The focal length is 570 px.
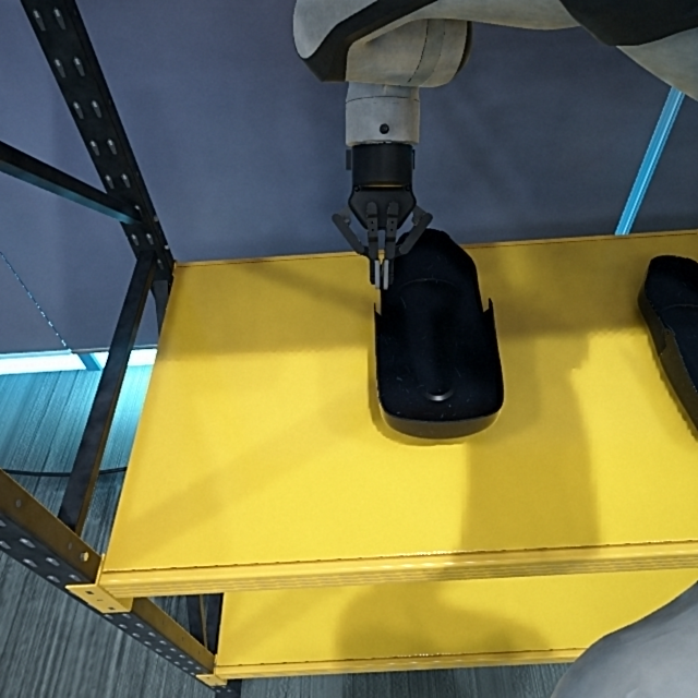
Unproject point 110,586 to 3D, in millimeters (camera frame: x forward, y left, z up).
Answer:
(604, 253, -252)

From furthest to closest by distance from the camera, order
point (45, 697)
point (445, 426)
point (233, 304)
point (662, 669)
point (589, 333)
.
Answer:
point (45, 697)
point (233, 304)
point (589, 333)
point (445, 426)
point (662, 669)

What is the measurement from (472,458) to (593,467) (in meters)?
0.136

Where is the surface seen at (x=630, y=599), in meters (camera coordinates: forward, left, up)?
(1.060, -0.526, -0.467)

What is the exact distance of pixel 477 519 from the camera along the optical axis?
0.620 m

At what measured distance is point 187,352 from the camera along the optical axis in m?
0.792

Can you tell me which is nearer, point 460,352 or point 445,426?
point 445,426

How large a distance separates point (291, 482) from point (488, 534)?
0.740ft

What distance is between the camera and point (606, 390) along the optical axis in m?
0.715

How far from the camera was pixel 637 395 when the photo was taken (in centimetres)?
70.8

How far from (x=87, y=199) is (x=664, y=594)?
1.164m

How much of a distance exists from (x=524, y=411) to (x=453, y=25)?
1.426ft

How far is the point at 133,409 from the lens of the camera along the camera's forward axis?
1.677m

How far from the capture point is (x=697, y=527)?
0.602 m

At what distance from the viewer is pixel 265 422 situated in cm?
71.3

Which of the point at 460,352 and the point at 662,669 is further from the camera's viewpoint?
the point at 460,352

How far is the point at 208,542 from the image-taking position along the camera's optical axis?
0.621 metres

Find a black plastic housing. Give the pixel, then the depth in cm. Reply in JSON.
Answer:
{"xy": [443, 346], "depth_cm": 70.7}
